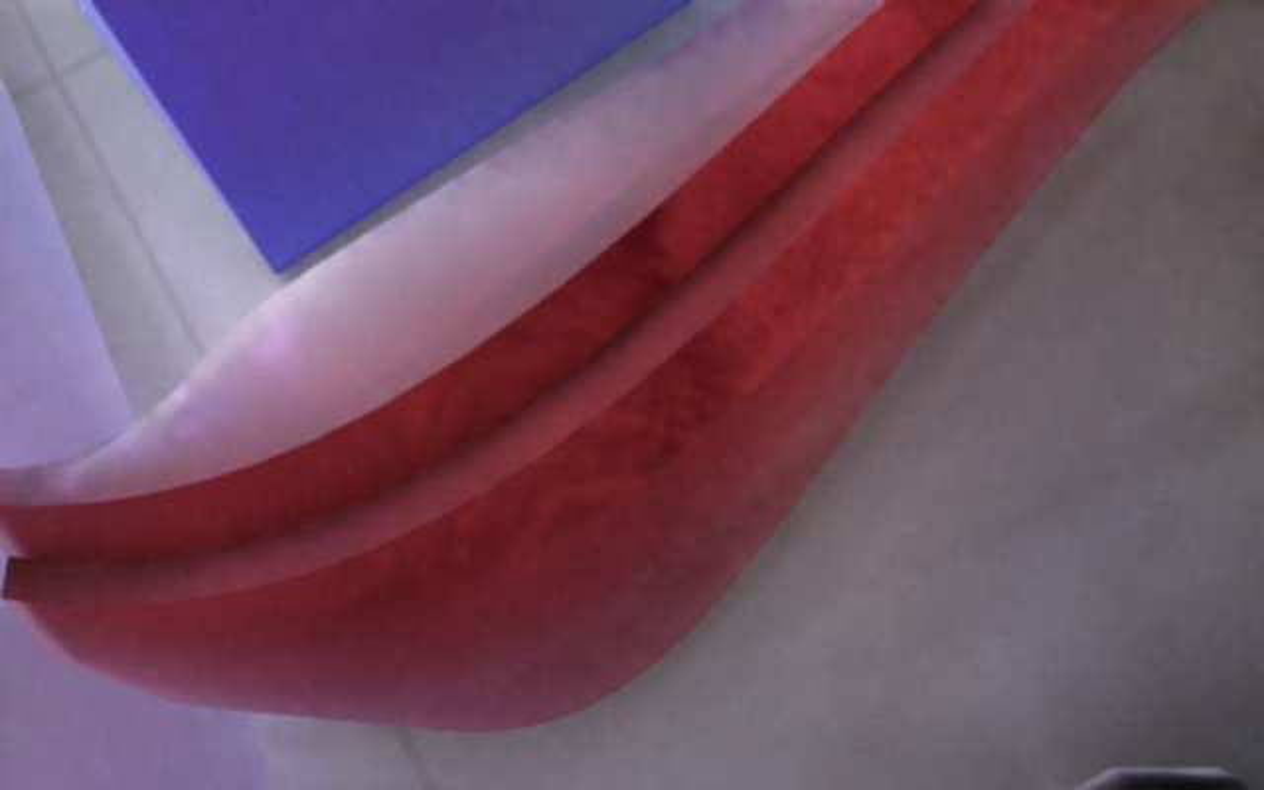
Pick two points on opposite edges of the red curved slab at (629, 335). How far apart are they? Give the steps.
Physical span: about 17.4 cm
Edge pixels: (507, 146), (764, 543)
Span in pixels = sqrt((764 - 507)^2 + (543 - 146)^2) = 473 px
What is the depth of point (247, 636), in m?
0.270
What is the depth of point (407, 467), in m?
0.270
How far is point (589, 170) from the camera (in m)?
0.352
